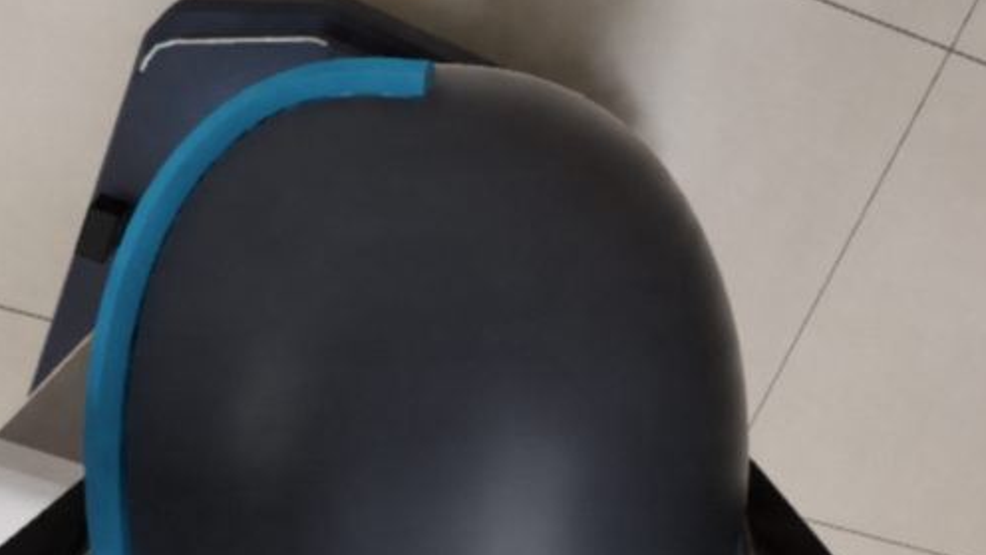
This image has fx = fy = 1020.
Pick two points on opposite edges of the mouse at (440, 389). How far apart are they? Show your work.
Real span ≈ 5.2 cm
Edge pixels: (87, 389), (744, 389)
Span in the image = 744 - 87 = 657 px
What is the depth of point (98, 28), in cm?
98.5
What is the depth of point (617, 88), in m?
1.050
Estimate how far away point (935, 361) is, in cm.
122.4
